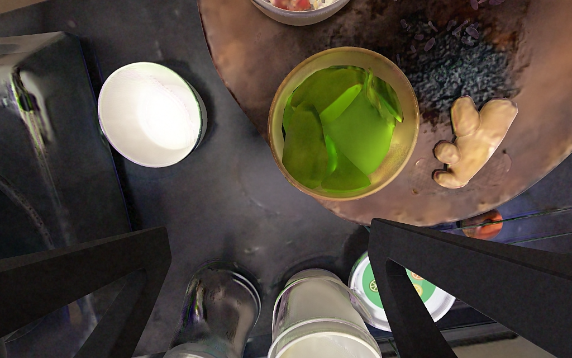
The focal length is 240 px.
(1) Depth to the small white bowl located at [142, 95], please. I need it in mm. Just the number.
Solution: 298
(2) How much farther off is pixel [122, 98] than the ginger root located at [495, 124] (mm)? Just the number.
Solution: 65
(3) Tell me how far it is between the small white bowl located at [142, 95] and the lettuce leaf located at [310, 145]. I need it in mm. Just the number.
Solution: 235
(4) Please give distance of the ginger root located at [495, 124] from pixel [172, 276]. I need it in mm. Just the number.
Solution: 448
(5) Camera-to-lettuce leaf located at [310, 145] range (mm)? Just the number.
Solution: 192
